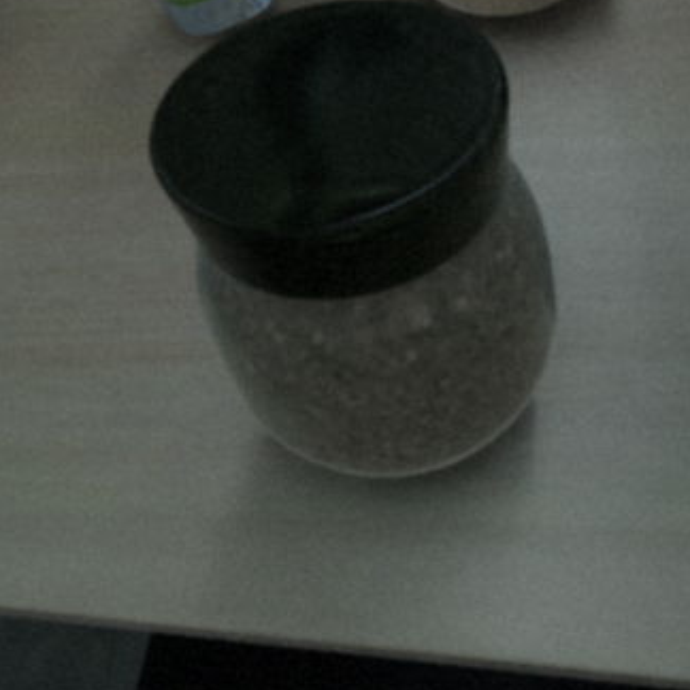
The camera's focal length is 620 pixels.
**What's the depth of the spot at column 371, row 99 in this frame, in centimetres? Format: JSON**
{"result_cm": 10.6}

**What's the depth of the spot at column 107, row 678 in this frame, in centimetres? Format: JSON**
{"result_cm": 88.4}

**What's the depth of the spot at column 233, row 39 in this frame, in centimetres? Format: JSON**
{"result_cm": 12.4}

**What's the depth of the spot at column 273, row 214 in this frame, in centimetres? Format: JSON**
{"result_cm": 9.6}

**What's the depth of the spot at column 435, row 47 in this frame, in centimetres? Format: JSON**
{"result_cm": 11.1}

**What's the depth of the spot at column 403, row 139 in this frame, in centimetres? Format: JSON**
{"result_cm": 9.9}

